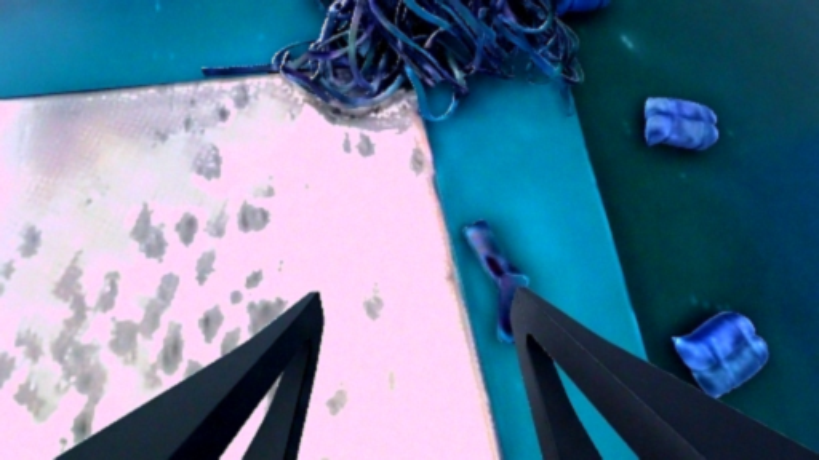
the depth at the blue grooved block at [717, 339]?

It's 18.6 cm away.

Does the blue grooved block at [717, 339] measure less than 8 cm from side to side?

Yes

